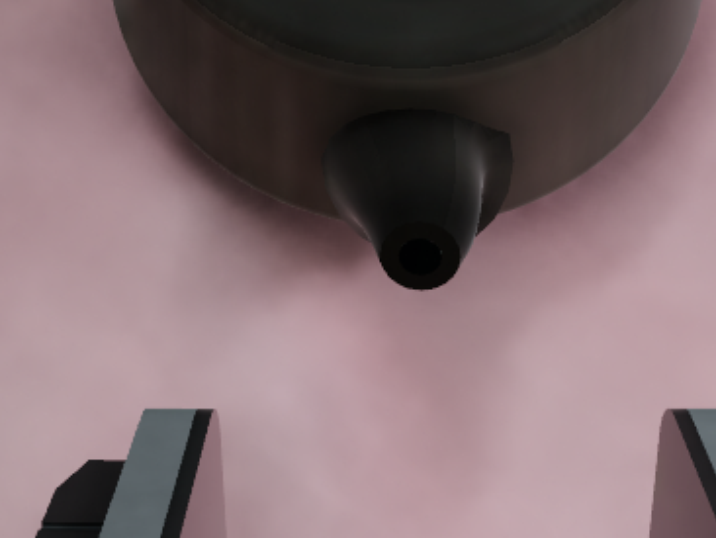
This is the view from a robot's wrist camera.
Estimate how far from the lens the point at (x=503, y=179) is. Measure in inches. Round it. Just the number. 8
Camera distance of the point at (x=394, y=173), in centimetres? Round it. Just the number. 18
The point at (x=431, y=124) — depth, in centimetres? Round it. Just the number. 18
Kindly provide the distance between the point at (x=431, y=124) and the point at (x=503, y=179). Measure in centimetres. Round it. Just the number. 2
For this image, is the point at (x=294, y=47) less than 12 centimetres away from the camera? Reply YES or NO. NO
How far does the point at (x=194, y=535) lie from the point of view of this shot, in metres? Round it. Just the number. 0.12
